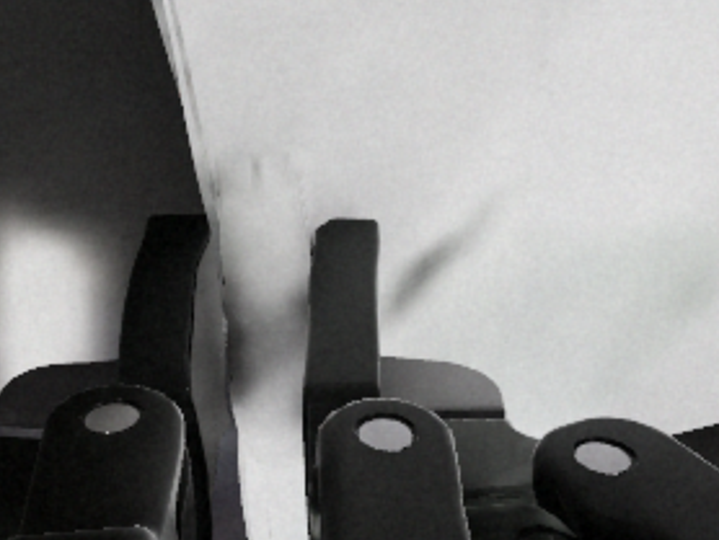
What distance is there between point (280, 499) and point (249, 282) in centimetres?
6.9

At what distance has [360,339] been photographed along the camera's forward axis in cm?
18.1

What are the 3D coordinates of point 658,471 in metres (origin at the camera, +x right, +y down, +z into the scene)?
(0.026, 0.017, 0.159)

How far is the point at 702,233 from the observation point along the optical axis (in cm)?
24.9

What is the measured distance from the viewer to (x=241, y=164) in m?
0.188

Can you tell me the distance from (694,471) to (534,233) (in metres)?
0.082

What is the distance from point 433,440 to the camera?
16.3 centimetres

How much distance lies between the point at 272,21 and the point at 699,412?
128 millimetres

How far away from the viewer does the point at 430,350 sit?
24.2 centimetres

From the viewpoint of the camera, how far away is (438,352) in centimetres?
24.3

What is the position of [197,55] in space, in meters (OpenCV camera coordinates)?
(-0.016, -0.022, 0.182)

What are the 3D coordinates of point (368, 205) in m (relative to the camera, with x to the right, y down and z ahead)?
(0.001, -0.007, 0.209)

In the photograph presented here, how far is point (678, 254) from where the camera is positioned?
0.824 feet

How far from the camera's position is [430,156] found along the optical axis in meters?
0.213

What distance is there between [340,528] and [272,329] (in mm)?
43

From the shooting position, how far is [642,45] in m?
0.220
